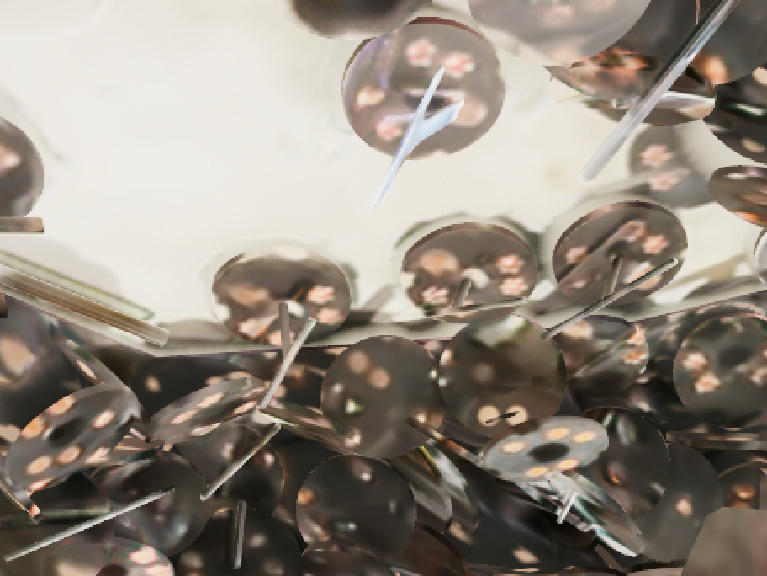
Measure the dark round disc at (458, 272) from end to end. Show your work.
Physical size ≈ 2.5 cm
Endpoints: (400, 272), (537, 272)
Size in pixels = 537 − 400 = 137 px
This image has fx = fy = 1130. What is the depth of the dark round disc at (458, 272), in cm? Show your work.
Depth = focal length × physical size ÷ size in pixels = 1130 × 2.5 ÷ 137 = 20.6 cm
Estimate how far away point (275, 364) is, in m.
0.23
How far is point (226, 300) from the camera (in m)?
0.21
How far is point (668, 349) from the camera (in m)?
0.23
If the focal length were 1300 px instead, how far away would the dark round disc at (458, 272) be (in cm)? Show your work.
Depth = focal length × physical size ÷ size in pixels = 1300 × 2.5 ÷ 137 = 23.7 cm
